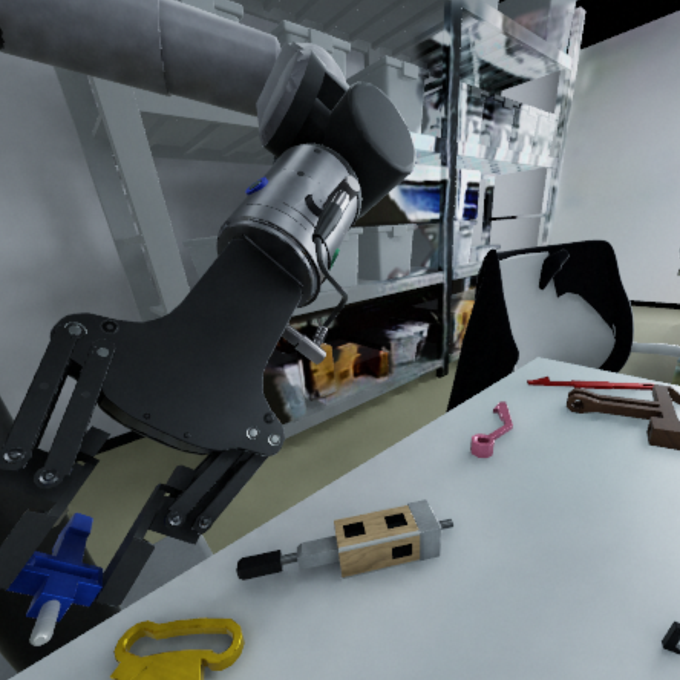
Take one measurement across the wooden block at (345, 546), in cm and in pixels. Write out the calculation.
Real size ≈ 15.3 cm
Opposite edges: (236, 570), (453, 524)
Size in the image = √((453 − 236)² + (570 − 524)²) = 222 px
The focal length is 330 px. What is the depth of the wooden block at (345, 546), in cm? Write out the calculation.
Distance = focal length × real size / size in the image = 330 × 15.3 / 222 = 22.7 cm
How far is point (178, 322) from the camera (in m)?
0.133
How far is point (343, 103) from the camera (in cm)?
19.4
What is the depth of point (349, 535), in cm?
23.7
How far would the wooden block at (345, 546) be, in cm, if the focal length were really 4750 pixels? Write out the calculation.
Distance = focal length × real size / size in the image = 4750 × 15.3 / 222 = 327.4 cm
